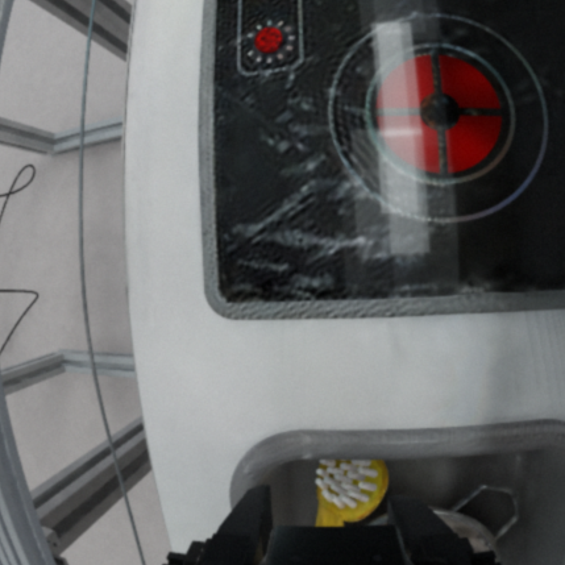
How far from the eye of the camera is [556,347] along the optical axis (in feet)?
0.494

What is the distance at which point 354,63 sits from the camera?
157mm

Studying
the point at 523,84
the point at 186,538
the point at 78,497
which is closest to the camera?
the point at 523,84

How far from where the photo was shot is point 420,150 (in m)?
0.154

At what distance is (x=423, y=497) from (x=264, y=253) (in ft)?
0.572

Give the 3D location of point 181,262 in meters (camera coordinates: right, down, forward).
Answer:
(-0.045, -0.009, 0.186)

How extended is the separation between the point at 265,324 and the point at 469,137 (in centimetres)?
11.3

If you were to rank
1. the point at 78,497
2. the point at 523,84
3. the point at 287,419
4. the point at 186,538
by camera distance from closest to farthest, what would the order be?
the point at 523,84
the point at 287,419
the point at 186,538
the point at 78,497

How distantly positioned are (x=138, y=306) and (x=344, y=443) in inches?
4.37

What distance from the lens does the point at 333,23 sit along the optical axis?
6.20 inches

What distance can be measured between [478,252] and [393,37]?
0.096 m

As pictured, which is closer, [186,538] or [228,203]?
[228,203]

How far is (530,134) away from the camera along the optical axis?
0.469 feet

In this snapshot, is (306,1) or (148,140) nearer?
(306,1)

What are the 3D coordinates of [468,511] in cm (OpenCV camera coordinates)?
(11.0, 14.2, 21.7)

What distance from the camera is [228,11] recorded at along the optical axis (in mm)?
168

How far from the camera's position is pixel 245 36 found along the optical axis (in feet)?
0.548

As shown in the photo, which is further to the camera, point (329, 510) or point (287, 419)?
point (329, 510)

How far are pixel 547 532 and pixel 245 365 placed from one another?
0.619 ft

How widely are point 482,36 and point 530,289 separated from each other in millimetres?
108

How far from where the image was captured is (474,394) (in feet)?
0.527

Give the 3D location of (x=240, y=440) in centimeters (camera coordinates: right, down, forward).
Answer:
(-2.0, 7.2, 18.7)

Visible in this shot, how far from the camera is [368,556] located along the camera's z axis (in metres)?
0.068
